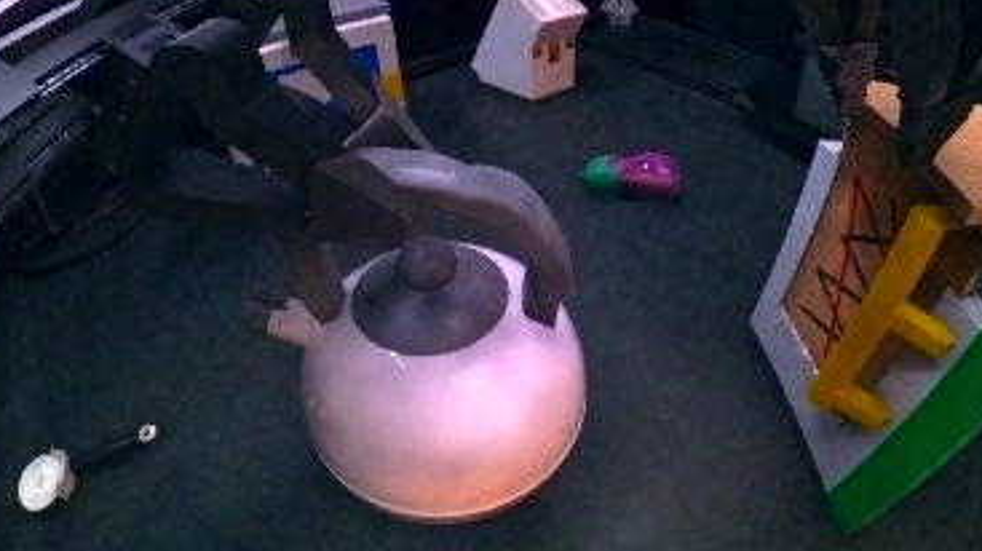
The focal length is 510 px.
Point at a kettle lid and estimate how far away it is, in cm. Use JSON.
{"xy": [445, 316], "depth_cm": 16.6}
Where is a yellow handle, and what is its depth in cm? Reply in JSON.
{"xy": [932, 341], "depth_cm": 11.6}
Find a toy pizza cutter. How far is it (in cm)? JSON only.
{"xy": [41, 490], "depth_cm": 23.9}
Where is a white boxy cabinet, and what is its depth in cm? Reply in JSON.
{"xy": [854, 482], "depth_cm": 16.8}
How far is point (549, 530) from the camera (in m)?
0.218
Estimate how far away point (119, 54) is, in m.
0.088
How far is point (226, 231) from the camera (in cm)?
42.3
